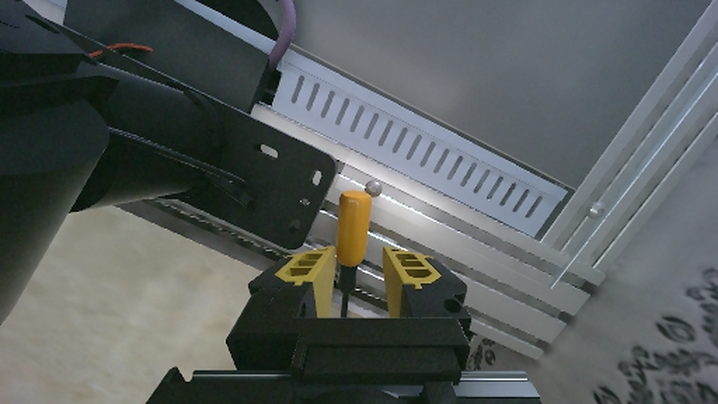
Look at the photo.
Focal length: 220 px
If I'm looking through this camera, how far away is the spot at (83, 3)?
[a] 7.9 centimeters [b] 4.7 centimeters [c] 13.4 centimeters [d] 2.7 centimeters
c
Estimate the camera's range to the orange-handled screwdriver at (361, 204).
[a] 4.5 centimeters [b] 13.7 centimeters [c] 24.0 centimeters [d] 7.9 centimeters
b
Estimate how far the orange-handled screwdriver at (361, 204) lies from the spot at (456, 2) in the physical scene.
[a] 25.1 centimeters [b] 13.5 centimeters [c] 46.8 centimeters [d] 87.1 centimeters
b
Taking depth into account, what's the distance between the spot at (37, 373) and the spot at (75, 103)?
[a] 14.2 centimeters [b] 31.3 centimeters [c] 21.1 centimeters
b
